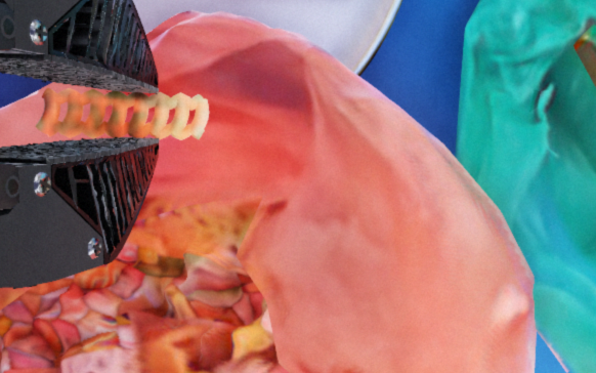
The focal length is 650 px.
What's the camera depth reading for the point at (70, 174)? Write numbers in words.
fourteen centimetres
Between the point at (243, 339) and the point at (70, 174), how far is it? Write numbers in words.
fifteen centimetres
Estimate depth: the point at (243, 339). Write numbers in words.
twenty-seven centimetres
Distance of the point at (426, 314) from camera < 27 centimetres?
yes
